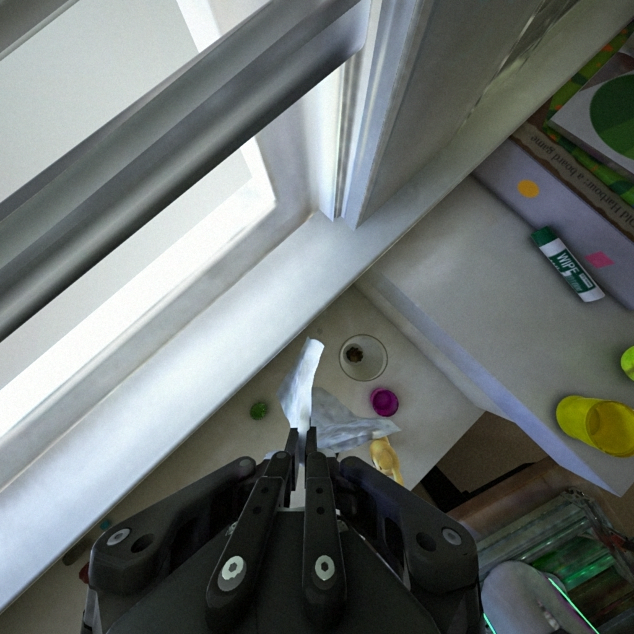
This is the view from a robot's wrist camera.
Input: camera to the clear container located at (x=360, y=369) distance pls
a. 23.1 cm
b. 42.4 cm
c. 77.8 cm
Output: b.
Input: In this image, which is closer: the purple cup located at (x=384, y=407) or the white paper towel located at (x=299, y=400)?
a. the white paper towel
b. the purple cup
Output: a.
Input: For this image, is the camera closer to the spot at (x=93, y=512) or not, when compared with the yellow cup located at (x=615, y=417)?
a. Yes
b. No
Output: a.
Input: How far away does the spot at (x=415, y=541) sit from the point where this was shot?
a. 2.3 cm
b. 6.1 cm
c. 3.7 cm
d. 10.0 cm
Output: b.
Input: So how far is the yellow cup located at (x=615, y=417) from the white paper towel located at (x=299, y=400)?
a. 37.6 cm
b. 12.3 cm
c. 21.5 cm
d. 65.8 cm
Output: a.
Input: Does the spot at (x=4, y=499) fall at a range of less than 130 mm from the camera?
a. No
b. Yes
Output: a.
